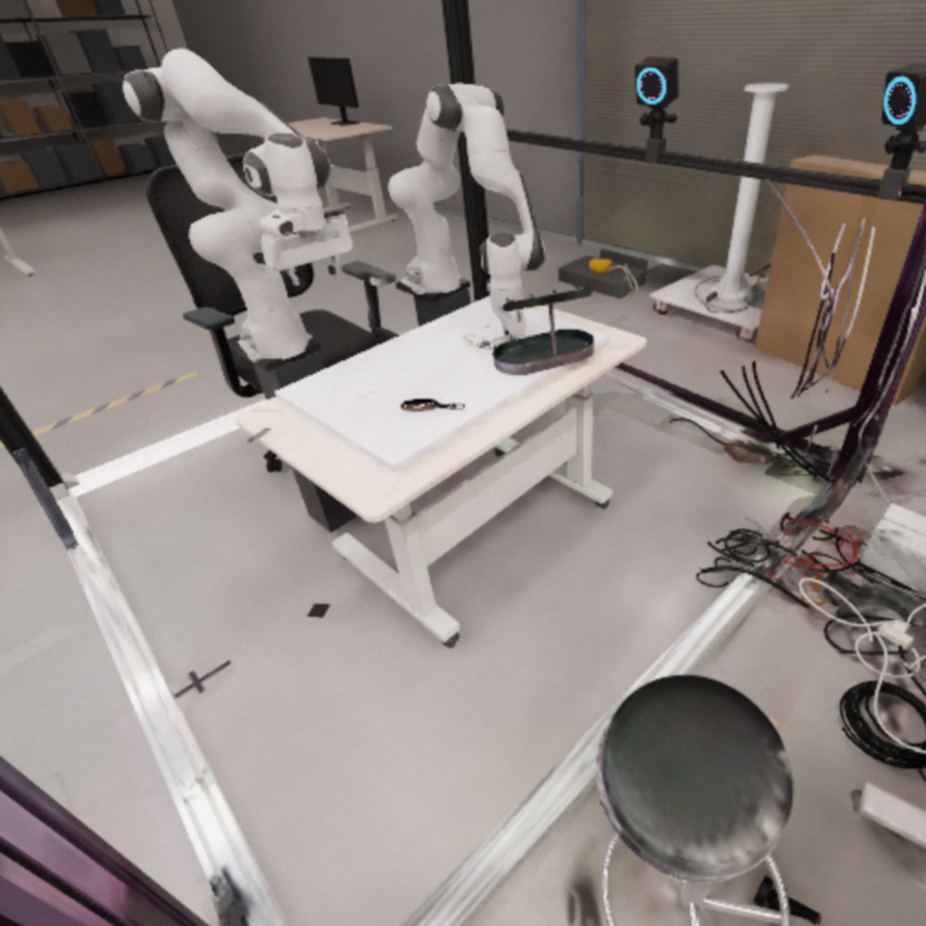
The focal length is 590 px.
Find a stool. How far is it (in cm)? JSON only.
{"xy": [707, 775], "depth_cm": 90.8}
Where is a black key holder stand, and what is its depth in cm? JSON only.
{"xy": [542, 346], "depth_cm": 168.9}
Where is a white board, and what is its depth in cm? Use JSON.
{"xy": [357, 388], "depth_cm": 153.9}
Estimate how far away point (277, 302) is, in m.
1.588
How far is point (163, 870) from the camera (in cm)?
122.7
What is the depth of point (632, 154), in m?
2.216
